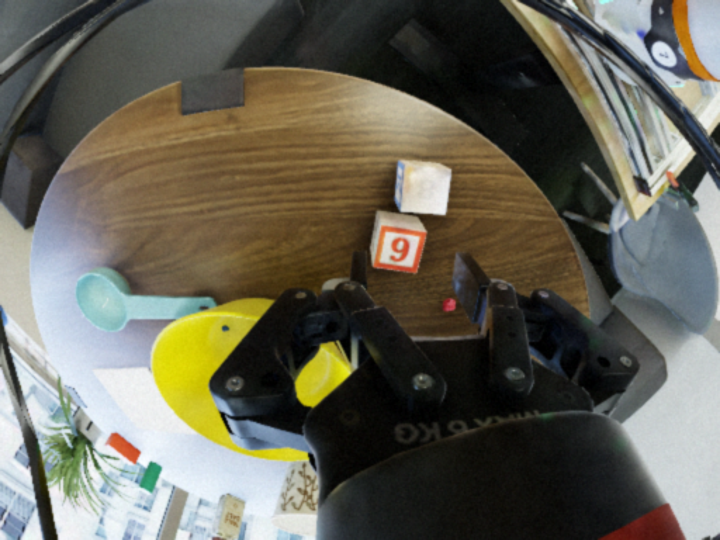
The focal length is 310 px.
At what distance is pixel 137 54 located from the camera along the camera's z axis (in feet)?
2.05

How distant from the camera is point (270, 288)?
242 mm

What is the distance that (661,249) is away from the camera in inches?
31.18

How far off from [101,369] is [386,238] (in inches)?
15.55

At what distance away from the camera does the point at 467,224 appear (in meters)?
0.22

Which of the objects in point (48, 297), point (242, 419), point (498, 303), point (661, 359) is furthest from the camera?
point (661, 359)

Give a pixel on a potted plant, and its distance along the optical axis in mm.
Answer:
(62, 449), 471 mm

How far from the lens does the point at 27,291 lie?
61.9cm

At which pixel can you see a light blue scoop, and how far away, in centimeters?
(108, 298), 23.9 centimeters

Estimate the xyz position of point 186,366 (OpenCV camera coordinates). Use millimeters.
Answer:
(-152, 84, 236)

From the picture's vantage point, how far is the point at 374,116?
184 millimetres

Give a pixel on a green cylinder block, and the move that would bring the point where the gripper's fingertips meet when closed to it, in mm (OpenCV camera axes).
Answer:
(153, 476), offset (-398, 373, 222)

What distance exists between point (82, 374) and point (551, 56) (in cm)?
83.3

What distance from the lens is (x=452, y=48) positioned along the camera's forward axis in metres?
0.97

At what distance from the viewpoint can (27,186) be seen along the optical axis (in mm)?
609

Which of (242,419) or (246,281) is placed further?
(246,281)

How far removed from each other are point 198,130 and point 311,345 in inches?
6.68

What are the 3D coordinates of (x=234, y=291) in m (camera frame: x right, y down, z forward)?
(-0.103, 0.018, 0.243)

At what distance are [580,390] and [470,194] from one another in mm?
163

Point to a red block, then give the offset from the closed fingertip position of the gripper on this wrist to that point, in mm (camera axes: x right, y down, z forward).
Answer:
(113, 442), offset (-445, 294, 188)

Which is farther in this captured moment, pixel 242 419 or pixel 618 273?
pixel 618 273
